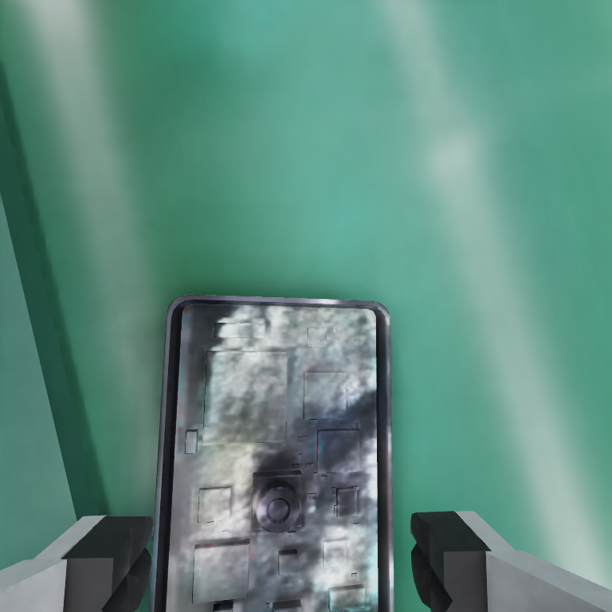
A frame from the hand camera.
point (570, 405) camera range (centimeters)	14
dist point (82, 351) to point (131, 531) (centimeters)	7
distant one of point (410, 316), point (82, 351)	point (410, 316)
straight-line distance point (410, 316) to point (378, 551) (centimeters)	9
